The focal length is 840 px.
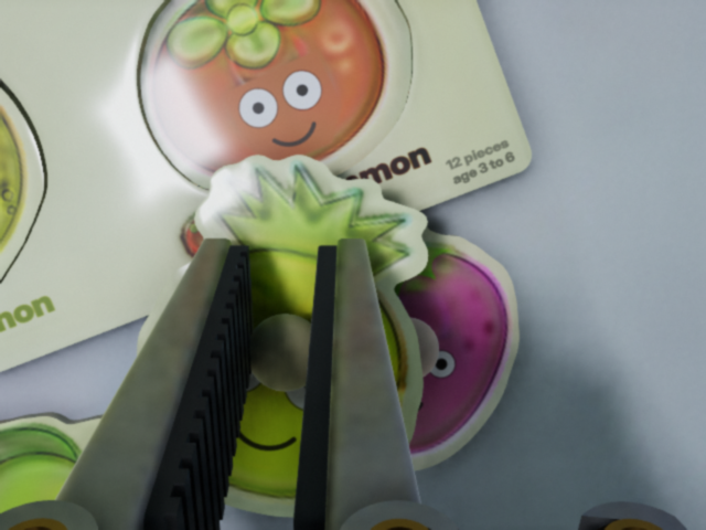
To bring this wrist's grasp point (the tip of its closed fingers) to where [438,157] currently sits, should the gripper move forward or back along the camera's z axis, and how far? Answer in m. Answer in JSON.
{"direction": "forward", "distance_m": 0.029}

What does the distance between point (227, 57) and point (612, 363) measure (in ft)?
0.334

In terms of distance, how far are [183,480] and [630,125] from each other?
0.126 meters

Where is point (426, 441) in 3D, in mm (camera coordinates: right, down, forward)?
(15, 37, 175)

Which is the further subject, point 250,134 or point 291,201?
point 250,134

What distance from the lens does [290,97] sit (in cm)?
16.8

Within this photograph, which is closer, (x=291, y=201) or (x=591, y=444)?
(x=291, y=201)

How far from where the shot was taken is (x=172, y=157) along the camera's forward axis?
170 millimetres

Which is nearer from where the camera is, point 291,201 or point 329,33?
point 291,201

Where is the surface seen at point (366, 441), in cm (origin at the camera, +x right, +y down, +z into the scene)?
(0.1, 1.8, 8.7)

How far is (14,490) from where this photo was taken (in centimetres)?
17.5

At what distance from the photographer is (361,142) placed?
0.555 ft

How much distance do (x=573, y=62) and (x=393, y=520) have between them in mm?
126

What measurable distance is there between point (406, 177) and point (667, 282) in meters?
0.060

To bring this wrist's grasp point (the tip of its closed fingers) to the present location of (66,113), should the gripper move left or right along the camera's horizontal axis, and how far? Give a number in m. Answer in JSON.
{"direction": "left", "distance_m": 0.046}

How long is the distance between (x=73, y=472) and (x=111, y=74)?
0.102 meters

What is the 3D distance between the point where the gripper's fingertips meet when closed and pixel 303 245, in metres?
0.012

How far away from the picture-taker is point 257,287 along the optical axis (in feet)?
0.473

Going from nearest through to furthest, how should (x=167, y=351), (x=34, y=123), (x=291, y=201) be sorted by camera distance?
(x=167, y=351) < (x=291, y=201) < (x=34, y=123)

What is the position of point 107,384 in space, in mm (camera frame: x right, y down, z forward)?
(-52, 25, 177)

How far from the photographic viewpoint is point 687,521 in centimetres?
18.1

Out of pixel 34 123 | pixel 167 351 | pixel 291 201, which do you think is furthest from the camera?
pixel 34 123

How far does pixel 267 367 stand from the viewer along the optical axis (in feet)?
0.439

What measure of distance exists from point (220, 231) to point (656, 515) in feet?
0.300

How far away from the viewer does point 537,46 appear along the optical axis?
0.560ft

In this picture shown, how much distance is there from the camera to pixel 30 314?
16.9 centimetres

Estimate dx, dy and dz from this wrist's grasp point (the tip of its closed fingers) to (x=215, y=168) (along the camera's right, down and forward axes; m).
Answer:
(-0.017, -0.026, 0.033)
